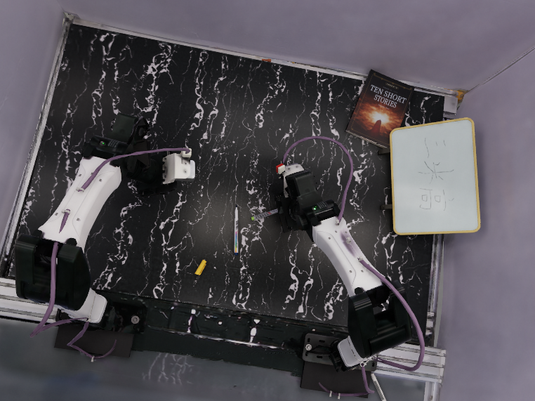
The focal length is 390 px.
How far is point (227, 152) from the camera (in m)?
1.09
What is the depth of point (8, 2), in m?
0.87
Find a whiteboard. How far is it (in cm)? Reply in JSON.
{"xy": [421, 208], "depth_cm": 105.8}
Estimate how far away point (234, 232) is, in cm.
105.2
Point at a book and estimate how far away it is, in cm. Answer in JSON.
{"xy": [369, 112], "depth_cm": 113.5}
